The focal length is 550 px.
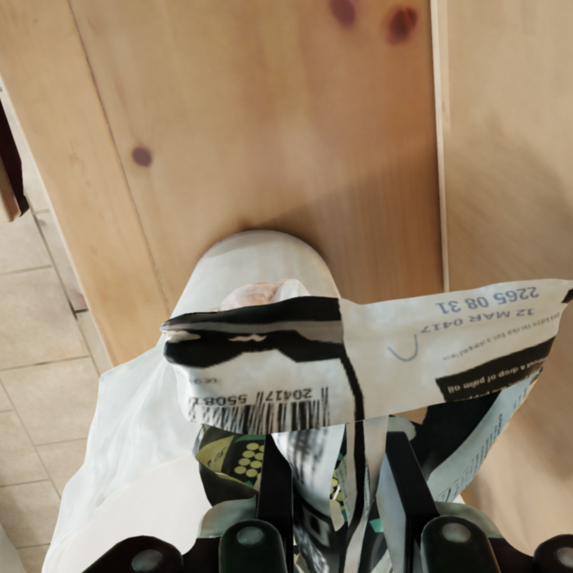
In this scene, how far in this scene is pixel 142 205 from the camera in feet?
1.774

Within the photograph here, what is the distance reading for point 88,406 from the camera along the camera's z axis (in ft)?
5.780

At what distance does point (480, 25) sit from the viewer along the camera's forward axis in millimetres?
380

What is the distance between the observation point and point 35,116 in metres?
0.500

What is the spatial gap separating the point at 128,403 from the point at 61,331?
4.703 ft

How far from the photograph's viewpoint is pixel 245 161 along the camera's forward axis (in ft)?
1.718

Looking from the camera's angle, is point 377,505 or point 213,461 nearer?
point 377,505

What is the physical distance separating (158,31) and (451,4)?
0.243 metres

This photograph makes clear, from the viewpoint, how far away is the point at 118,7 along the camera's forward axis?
0.461 m

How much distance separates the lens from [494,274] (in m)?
0.444

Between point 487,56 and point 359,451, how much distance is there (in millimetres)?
351

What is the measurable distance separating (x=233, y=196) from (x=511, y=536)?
0.428 m

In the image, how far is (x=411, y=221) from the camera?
1.825ft

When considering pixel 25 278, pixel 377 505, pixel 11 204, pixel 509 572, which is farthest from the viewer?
pixel 25 278

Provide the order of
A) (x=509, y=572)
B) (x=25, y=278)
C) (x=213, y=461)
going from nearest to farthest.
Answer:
1. (x=509, y=572)
2. (x=213, y=461)
3. (x=25, y=278)

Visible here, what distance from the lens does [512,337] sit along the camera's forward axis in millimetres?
136

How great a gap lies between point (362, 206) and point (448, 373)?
0.437m

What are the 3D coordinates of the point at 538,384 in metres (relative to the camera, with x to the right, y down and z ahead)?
(0.186, 0.073, 0.405)

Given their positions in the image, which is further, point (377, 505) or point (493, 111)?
point (493, 111)

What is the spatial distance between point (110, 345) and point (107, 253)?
11.3 cm

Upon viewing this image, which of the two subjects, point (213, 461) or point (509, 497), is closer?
point (213, 461)

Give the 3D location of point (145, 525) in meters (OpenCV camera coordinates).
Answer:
(-0.098, 0.167, 0.382)

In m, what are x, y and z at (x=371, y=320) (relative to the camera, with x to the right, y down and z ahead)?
(0.019, 0.008, 0.125)
